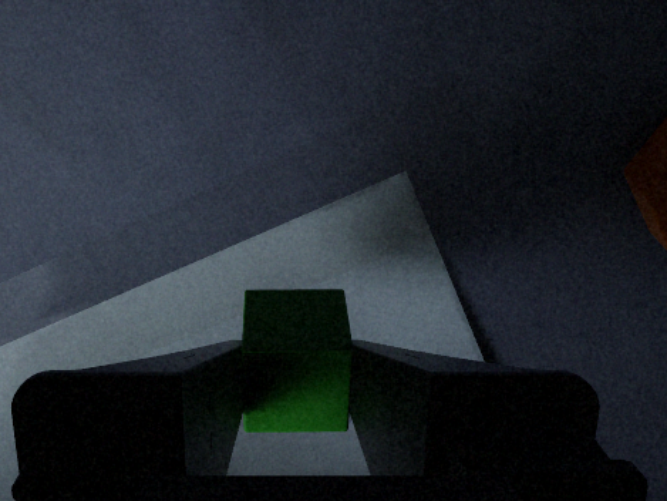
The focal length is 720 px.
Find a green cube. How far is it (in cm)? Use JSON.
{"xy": [299, 355], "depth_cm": 17.1}
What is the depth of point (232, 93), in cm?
20.0
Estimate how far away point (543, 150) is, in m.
0.21
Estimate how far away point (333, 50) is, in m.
0.20
